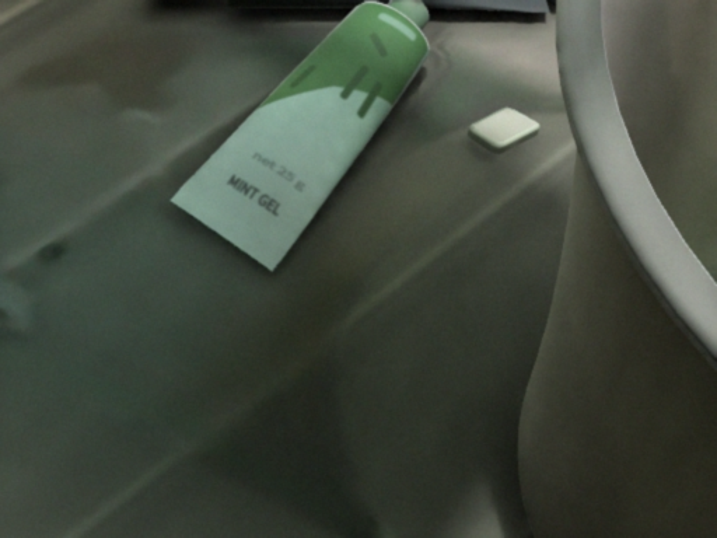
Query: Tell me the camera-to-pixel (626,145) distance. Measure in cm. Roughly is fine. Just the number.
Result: 15
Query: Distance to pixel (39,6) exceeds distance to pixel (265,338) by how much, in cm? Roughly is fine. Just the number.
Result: 5
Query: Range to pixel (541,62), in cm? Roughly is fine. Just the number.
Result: 34
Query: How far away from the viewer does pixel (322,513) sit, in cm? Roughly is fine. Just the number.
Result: 27
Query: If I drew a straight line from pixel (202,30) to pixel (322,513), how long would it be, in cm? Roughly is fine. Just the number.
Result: 14
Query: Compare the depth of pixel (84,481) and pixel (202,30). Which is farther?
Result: pixel (202,30)
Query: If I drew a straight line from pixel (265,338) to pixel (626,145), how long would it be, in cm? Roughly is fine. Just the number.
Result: 16
